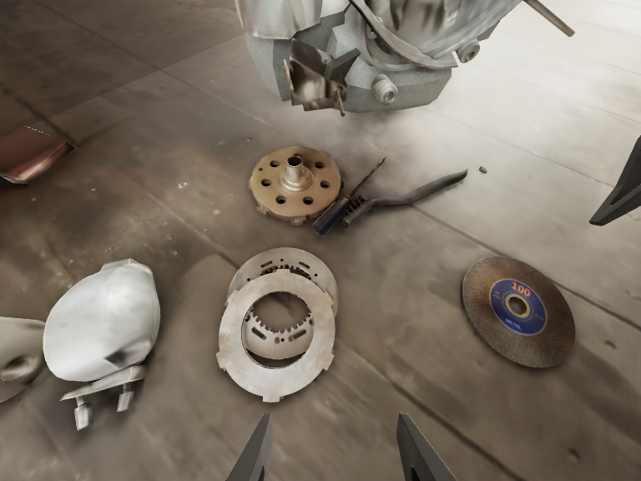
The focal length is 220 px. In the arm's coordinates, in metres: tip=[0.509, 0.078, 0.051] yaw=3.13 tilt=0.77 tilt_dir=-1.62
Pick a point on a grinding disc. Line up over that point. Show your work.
Grinding disc: at (501, 330)
Where the gripper would land: (324, 386)
Gap right in the image ≈ 0.156 m
Gap up in the image ≈ 0.041 m
Image right, in the arm's axes = (cos(yaw), sin(yaw)) = (cos(3.13), sin(3.13)) = (-1.000, 0.012)
Image up, in the arm's axes = (-sin(yaw), cos(yaw)) = (-0.012, -1.000)
Move = gap right · image right + gap up · image up = 0.156 · (-1.000, 0.012) + 0.041 · (-0.012, -1.000) = (-0.156, -0.039) m
New position = tip + move = (0.509, 0.078) + (-0.156, -0.039) = (0.353, 0.039) m
Distance to move = √((-0.156)² + (-0.039)²) = 0.161 m
Already lined up (within 0.02 m)? 0.161 ≥ 0.02, so no
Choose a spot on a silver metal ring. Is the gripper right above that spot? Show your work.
Silver metal ring: at (244, 297)
Where the gripper would land: (324, 386)
Gap right in the image ≈ -0.071 m
Gap up in the image ≈ 0.067 m
Image right, in the arm's axes = (cos(yaw), sin(yaw)) = (cos(3.13), sin(3.13)) = (-1.000, 0.012)
Image up, in the arm's axes = (-sin(yaw), cos(yaw)) = (-0.012, -1.000)
Move = gap right · image right + gap up · image up = -0.071 · (-1.000, 0.012) + 0.067 · (-0.012, -1.000) = (0.070, -0.068) m
New position = tip + move = (0.509, 0.078) + (0.070, -0.068) = (0.579, 0.010) m
Distance to move = √(0.070² + (-0.068)²) = 0.098 m
Lined up (within 0.02 m)? 0.098 ≥ 0.02, so no
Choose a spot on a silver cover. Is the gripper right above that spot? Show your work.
Silver cover: at (114, 329)
Where the gripper would land: (324, 386)
Gap right in the image ≈ -0.141 m
Gap up in the image ≈ 0.039 m
Image right, in the arm's axes = (cos(yaw), sin(yaw)) = (cos(3.13), sin(3.13)) = (-1.000, 0.012)
Image up, in the arm's axes = (-sin(yaw), cos(yaw)) = (-0.012, -1.000)
Move = gap right · image right + gap up · image up = -0.141 · (-1.000, 0.012) + 0.039 · (-0.012, -1.000) = (0.141, -0.041) m
New position = tip + move = (0.509, 0.078) + (0.141, -0.041) = (0.650, 0.037) m
Distance to move = √(0.141² + (-0.041)²) = 0.147 m
Lined up (within 0.02 m)? 0.147 ≥ 0.02, so no
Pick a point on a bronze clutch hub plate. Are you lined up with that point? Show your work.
Bronze clutch hub plate: at (294, 162)
Where the gripper would land: (324, 386)
Gap right in the image ≈ -0.033 m
Gap up in the image ≈ 0.210 m
Image right, in the arm's axes = (cos(yaw), sin(yaw)) = (cos(3.13), sin(3.13)) = (-1.000, 0.012)
Image up, in the arm's axes = (-sin(yaw), cos(yaw)) = (-0.012, -1.000)
Move = gap right · image right + gap up · image up = -0.033 · (-1.000, 0.012) + 0.210 · (-0.012, -1.000) = (0.030, -0.210) m
New position = tip + move = (0.509, 0.078) + (0.030, -0.210) = (0.539, -0.132) m
Distance to move = √(0.030² + (-0.210)²) = 0.212 m
Lined up (within 0.02 m)? 0.212 ≥ 0.02, so no
